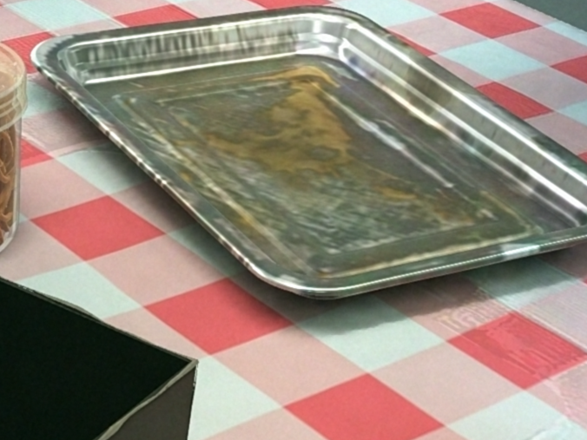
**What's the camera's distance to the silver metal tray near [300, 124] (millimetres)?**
approx. 828 mm

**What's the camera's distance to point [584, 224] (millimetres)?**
approx. 758 mm

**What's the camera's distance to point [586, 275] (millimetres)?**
approx. 726 mm

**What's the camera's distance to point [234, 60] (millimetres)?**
approx. 886 mm

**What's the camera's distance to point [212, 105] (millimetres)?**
approx. 838 mm

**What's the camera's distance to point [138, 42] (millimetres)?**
approx. 861 mm

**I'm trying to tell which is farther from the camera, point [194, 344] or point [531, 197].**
point [531, 197]

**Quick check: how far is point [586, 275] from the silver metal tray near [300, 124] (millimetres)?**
approx. 168 mm

